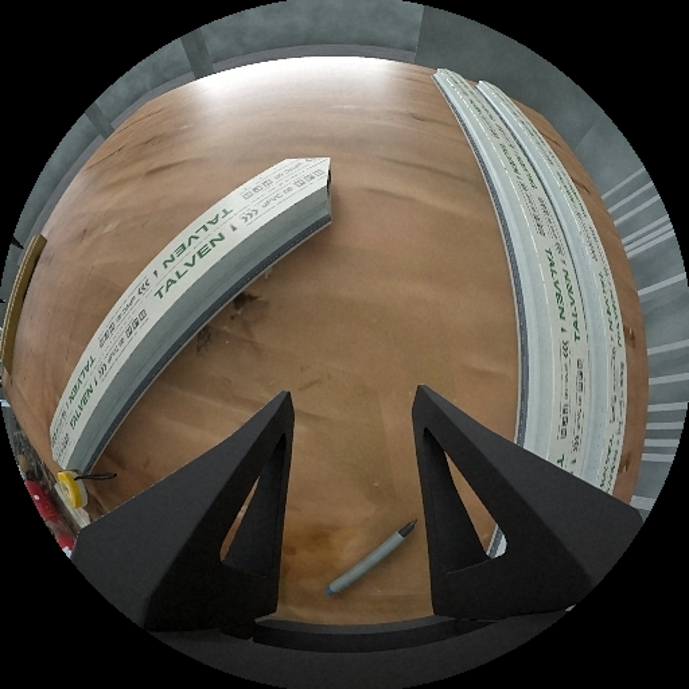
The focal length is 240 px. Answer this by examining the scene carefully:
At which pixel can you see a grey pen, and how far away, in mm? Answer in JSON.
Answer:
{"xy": [389, 548], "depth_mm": 167}

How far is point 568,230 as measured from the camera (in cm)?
24.5

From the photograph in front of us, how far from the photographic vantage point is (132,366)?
18.9 cm

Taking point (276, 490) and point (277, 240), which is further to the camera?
point (277, 240)

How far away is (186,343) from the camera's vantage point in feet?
0.71

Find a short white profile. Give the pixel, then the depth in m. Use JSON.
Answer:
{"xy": [205, 279], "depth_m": 0.198}

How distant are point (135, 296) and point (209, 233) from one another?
110 mm

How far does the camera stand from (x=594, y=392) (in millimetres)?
195

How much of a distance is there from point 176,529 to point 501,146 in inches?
20.74

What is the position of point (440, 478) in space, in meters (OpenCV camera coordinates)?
(0.030, 0.041, 0.062)

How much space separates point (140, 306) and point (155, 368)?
6.8 centimetres

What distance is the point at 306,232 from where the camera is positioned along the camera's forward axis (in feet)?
0.75

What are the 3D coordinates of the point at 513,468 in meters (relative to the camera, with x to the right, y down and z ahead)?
(0.030, 0.022, 0.031)

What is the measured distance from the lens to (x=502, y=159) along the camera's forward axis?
24.0 cm

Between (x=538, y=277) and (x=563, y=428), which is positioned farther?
(x=538, y=277)

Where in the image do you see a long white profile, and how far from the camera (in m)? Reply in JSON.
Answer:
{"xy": [548, 385], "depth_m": 0.182}

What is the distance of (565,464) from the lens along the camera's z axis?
15.7 centimetres

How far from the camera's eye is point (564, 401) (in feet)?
0.56

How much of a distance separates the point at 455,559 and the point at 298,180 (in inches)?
12.01

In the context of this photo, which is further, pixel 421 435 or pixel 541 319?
pixel 541 319
